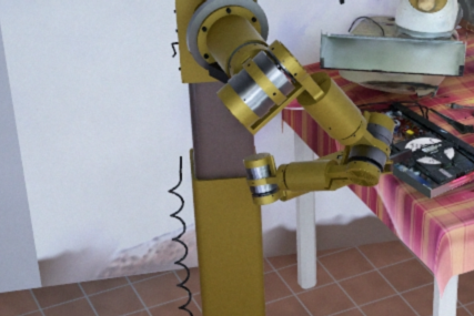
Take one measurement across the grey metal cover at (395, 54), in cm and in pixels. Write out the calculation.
Physical size ≈ 38.3 cm
Opposite edges: (319, 49), (464, 60)
Size in the image = √((464 − 319)² + (60 − 49)²) = 145 px
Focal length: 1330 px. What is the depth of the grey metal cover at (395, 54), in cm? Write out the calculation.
Depth = focal length × physical size / size in the image = 1330 × 38.3 / 145 = 351.3 cm
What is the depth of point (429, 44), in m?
3.527
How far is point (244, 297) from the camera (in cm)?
331.9
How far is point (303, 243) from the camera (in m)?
3.911
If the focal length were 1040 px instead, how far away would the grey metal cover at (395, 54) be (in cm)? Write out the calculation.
Depth = focal length × physical size / size in the image = 1040 × 38.3 / 145 = 274.7 cm
